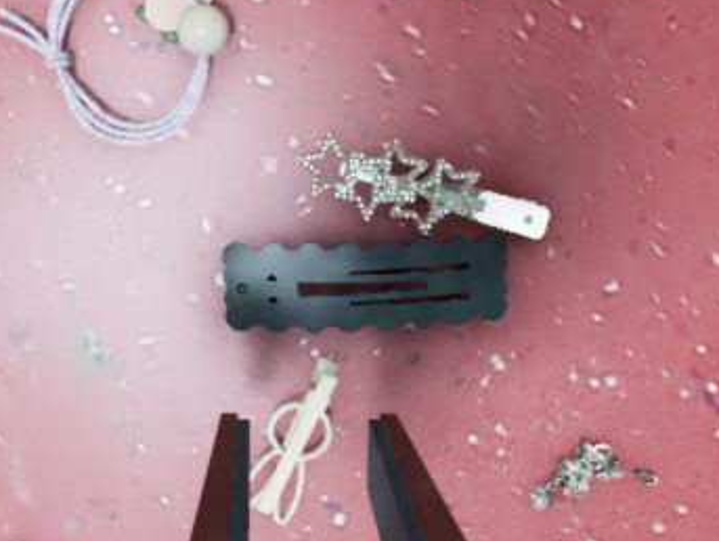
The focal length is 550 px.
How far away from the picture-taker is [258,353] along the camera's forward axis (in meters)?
0.178

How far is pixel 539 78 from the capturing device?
0.165 meters

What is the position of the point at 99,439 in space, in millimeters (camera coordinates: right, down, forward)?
(-85, 51, 179)

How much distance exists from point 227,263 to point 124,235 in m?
0.032

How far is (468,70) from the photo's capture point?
0.160 m

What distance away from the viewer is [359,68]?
0.155 m

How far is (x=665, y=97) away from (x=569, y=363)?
8.5 cm

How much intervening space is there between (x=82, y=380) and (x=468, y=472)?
0.410 ft

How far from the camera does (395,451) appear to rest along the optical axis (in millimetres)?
139

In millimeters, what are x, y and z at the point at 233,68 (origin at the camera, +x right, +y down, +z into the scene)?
(-38, -60, 148)

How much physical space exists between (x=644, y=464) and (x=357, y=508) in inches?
3.59

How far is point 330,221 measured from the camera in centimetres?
16.8

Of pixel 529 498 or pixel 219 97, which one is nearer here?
pixel 219 97

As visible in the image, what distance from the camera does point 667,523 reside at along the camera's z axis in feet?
0.721

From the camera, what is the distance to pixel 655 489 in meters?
0.215

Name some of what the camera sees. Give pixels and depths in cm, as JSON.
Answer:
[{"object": "black scalloped snap clip", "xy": [487, 305], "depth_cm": 18.2}, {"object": "pale pink rabbit hair clip", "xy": [300, 424], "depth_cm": 18.0}, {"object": "silver star hair clip", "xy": [399, 189], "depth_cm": 16.4}]
